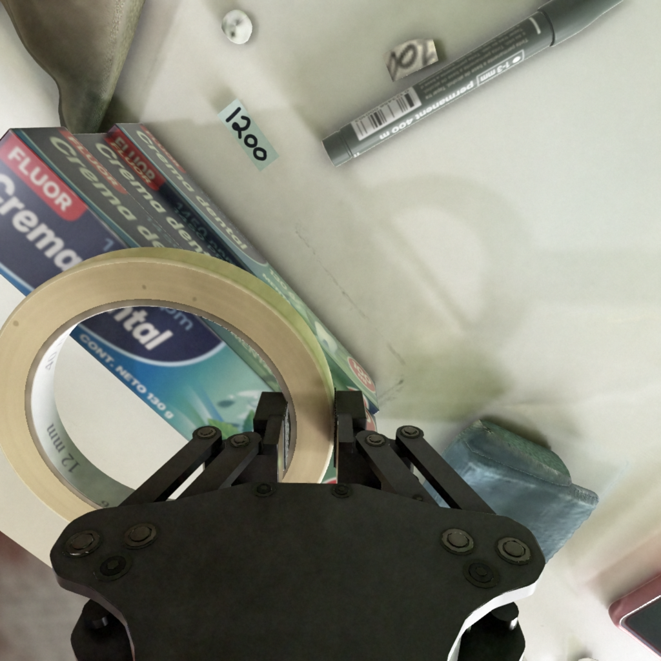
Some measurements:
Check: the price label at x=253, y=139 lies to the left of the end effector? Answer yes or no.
yes
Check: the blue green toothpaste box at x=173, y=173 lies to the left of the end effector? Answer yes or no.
yes
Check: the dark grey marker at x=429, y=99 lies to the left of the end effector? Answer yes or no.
no
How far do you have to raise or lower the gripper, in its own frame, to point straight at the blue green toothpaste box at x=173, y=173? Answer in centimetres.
6.3 up
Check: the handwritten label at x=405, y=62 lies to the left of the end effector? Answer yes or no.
no
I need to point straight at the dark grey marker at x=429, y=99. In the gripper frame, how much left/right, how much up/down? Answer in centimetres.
5.0 right, then 9.4 up
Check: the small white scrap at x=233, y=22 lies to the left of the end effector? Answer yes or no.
yes
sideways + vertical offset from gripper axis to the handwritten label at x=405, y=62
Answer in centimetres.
4.0 right, then 11.0 up
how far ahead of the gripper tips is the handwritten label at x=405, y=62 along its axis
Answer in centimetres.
11.7
